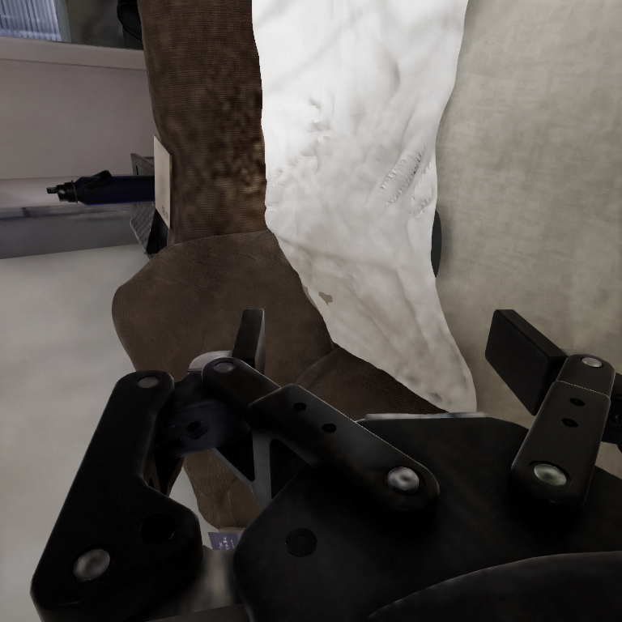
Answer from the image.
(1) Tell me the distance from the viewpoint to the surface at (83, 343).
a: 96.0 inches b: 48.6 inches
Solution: b
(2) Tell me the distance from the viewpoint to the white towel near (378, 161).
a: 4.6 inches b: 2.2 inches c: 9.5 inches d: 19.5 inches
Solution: c
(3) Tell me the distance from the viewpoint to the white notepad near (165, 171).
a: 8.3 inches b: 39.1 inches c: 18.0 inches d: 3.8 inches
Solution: b
